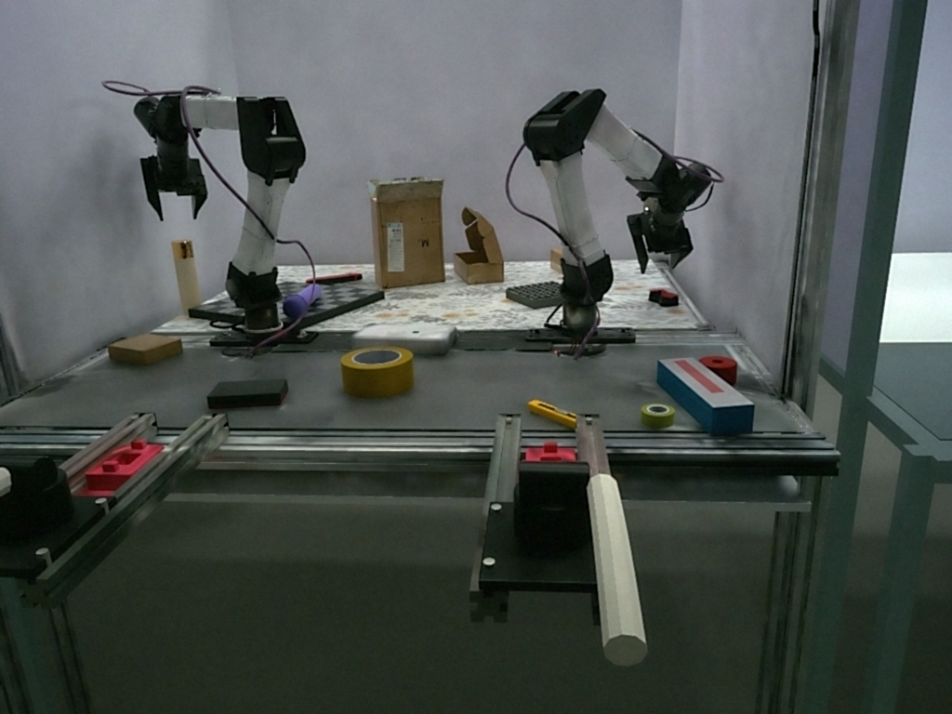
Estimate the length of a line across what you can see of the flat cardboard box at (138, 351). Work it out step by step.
Real size ≈ 12.5 cm
Opposite edges: (112, 359), (181, 338)
Size in pixels = √((181 − 112)² + (359 − 338)²) = 72 px
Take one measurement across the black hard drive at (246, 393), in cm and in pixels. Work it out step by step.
Real size ≈ 11.6 cm
Opposite edges: (207, 395), (288, 391)
Size in pixels = √((288 − 207)² + (395 − 391)²) = 81 px
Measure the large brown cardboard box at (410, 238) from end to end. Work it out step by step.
Real size ≈ 28.3 cm
Opposite edges: (405, 177), (414, 286)
Size in pixels = √((414 − 405)² + (286 − 177)²) = 109 px
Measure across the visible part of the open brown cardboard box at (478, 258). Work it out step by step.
Real size ≈ 18.1 cm
Opposite edges: (478, 211), (478, 284)
Size in pixels = 284 − 211 = 73 px
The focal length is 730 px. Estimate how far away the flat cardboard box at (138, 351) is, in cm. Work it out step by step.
Distance = focal length × real size / size in pixels = 730 × 12.5 / 72 = 126.7 cm
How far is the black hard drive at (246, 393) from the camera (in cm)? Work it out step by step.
Distance = focal length × real size / size in pixels = 730 × 11.6 / 81 = 104.5 cm
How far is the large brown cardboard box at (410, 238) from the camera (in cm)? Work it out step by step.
Distance = focal length × real size / size in pixels = 730 × 28.3 / 109 = 189.5 cm
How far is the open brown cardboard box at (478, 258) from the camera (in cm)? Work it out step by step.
Distance = focal length × real size / size in pixels = 730 × 18.1 / 73 = 181.0 cm
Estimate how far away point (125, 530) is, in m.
0.74
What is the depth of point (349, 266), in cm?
211.6
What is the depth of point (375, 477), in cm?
101.4
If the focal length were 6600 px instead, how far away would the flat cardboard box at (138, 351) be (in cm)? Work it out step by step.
Distance = focal length × real size / size in pixels = 6600 × 12.5 / 72 = 1145.8 cm
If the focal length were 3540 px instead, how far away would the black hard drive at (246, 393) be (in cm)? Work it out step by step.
Distance = focal length × real size / size in pixels = 3540 × 11.6 / 81 = 507.0 cm
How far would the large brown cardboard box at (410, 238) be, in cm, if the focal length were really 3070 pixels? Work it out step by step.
Distance = focal length × real size / size in pixels = 3070 × 28.3 / 109 = 797.1 cm
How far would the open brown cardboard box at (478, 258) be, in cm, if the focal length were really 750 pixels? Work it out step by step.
Distance = focal length × real size / size in pixels = 750 × 18.1 / 73 = 186.0 cm
